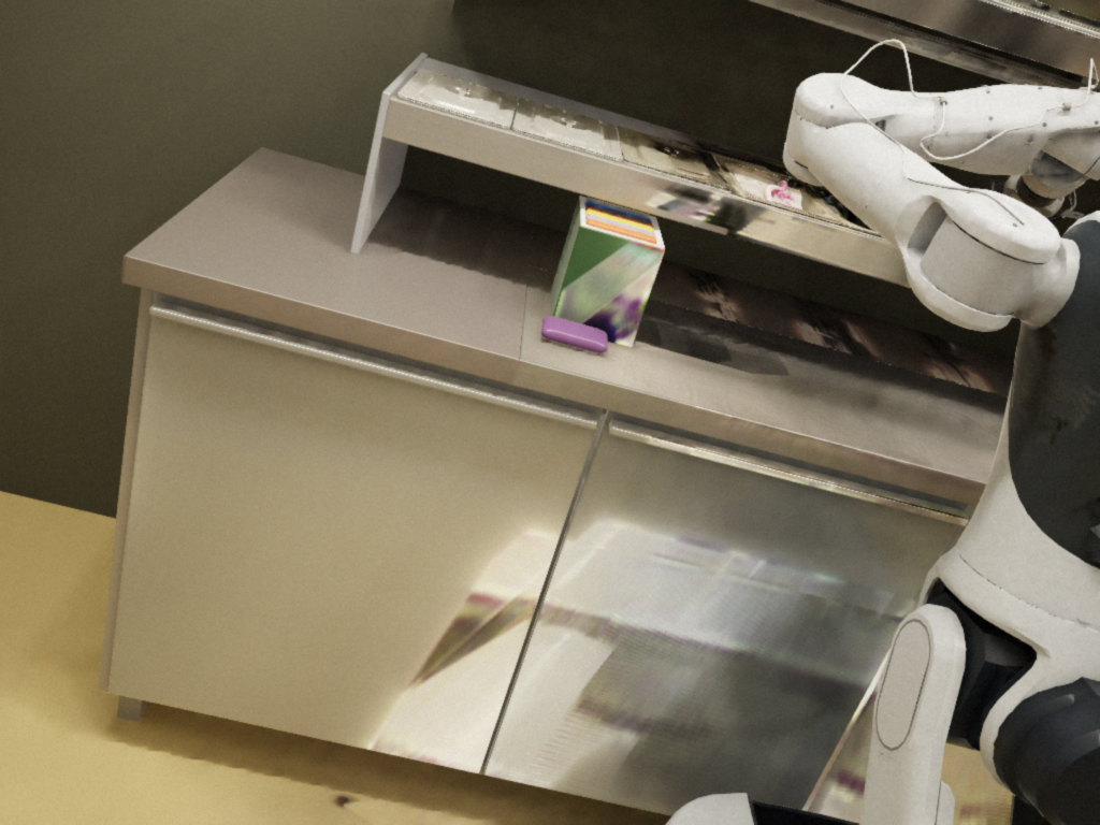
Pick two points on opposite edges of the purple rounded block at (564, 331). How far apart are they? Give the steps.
True span ≈ 9.9 cm
Opposite edges: (541, 325), (607, 343)
Span in the image = √((607 − 541)² + (343 − 325)²) = 68 px
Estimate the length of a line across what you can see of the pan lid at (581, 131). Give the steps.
True span ≈ 16.9 cm
Opposite edges: (515, 112), (619, 143)
Span in the image = √((619 − 515)² + (143 − 112)²) = 109 px
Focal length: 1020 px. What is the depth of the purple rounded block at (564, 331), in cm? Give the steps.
Distance from the camera = focal length × true span ÷ span in the image = 1020 × 9.9 ÷ 68 = 148.5 cm
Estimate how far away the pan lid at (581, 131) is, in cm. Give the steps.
Distance from the camera = focal length × true span ÷ span in the image = 1020 × 16.9 ÷ 109 = 158.1 cm
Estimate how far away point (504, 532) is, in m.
1.536
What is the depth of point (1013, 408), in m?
1.166
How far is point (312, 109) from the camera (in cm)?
188.6
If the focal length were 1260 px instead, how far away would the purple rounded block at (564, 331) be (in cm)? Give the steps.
Distance from the camera = focal length × true span ÷ span in the image = 1260 × 9.9 ÷ 68 = 183.4 cm
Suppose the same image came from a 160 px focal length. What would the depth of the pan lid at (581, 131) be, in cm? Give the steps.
Distance from the camera = focal length × true span ÷ span in the image = 160 × 16.9 ÷ 109 = 24.8 cm
